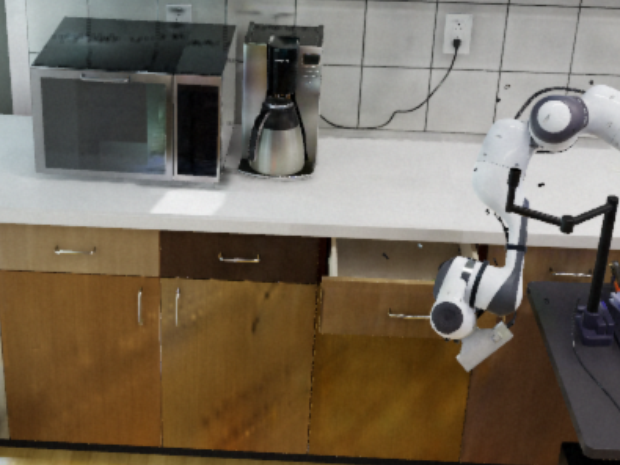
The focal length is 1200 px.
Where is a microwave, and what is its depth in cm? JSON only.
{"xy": [131, 123], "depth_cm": 317.2}
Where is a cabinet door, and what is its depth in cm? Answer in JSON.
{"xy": [66, 387], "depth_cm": 340.3}
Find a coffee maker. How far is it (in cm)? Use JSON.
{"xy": [297, 63], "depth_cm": 323.7}
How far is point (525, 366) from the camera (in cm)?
328.7
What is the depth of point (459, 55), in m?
3.51
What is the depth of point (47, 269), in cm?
322.6
